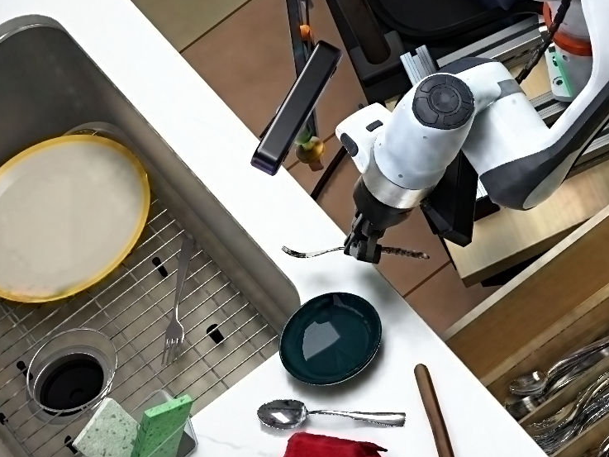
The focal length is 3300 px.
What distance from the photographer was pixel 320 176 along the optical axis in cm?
530.5

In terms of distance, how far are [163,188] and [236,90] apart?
0.975 meters

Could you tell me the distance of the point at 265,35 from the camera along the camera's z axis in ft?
18.094

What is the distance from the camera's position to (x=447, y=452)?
379.5cm

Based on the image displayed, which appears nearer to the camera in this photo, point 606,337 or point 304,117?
point 304,117

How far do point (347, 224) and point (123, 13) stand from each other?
0.956 m

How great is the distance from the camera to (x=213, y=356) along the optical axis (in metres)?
4.323

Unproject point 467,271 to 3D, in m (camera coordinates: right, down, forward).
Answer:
(0.208, 0.055, 4.213)

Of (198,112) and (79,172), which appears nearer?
(198,112)

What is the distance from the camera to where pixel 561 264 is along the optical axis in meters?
4.048

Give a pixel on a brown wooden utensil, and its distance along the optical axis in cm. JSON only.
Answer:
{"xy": [430, 403], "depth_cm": 384.0}

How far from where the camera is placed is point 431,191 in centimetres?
380.2

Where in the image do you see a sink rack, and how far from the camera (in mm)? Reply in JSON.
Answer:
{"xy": [2, 419], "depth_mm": 4331}

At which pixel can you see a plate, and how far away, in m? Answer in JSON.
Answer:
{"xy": [20, 235], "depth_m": 4.492}

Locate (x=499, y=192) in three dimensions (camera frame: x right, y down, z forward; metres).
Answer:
(0.220, -0.041, 3.731)

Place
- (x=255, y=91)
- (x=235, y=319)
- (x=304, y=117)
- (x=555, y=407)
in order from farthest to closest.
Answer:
(x=255, y=91), (x=235, y=319), (x=555, y=407), (x=304, y=117)

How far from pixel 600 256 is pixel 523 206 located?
35.9cm

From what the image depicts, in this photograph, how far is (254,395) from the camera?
3.947 metres

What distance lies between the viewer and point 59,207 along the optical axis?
14.752 ft

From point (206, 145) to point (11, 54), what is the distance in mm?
412
